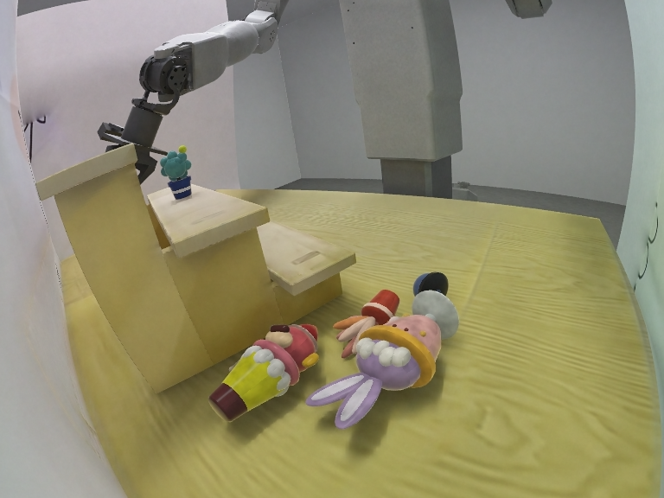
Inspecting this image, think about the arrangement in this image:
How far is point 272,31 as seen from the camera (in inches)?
25.39

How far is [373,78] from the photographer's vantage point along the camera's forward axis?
0.504m

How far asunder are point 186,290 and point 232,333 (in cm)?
5.2

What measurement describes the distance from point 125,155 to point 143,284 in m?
0.082

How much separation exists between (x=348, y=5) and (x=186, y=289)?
1.965ft

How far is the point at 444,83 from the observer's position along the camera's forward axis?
0.460 m

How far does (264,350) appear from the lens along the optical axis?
164 mm

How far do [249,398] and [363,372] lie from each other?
0.066 metres

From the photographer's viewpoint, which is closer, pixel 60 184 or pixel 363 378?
pixel 60 184

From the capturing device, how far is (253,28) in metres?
0.534

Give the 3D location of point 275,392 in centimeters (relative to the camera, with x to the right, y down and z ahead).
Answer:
(-3.3, 8.5, 15.8)

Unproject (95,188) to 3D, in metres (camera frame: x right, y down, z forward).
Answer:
(-0.133, -0.034, 0.127)

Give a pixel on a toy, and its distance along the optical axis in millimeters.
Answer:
(181, 184), 254 millimeters

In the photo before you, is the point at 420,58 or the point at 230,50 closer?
the point at 420,58

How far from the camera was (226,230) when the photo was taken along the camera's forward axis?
16.4 centimetres

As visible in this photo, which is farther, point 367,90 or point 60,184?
point 367,90

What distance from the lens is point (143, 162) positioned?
15.12 inches

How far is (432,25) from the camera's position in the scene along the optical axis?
1.317 ft
